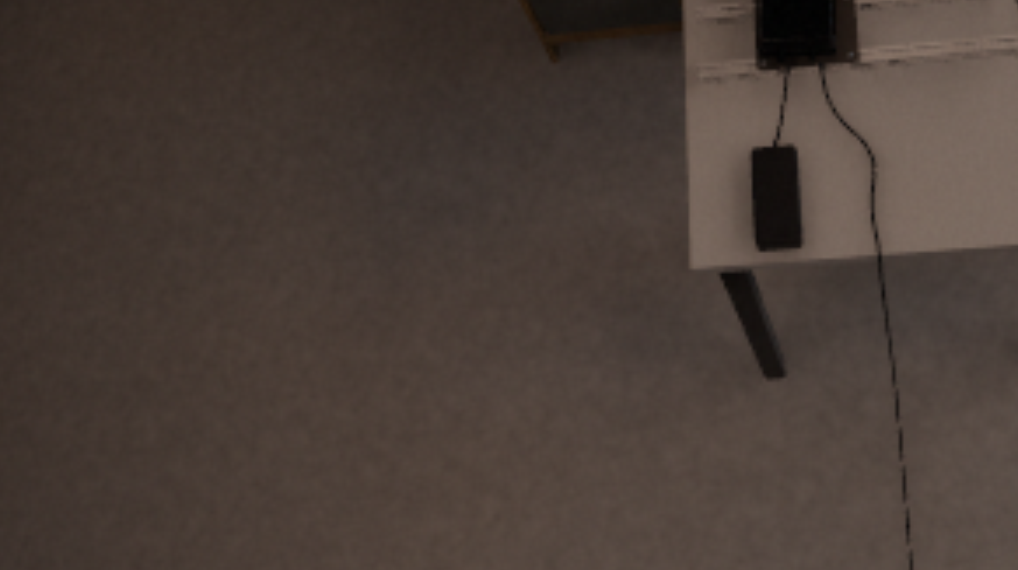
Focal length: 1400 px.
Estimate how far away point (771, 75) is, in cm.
181.7
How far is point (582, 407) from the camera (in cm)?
240.6
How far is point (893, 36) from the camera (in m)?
1.81
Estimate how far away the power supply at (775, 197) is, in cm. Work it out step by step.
True size ≈ 13.5 cm
Edge pixels: (773, 146), (779, 251)
Size in the image = √((779 − 773)² + (251 − 146)²) = 105 px
Depth = focal length × true size ÷ size in the image = 1400 × 13.5 ÷ 105 = 180.0 cm
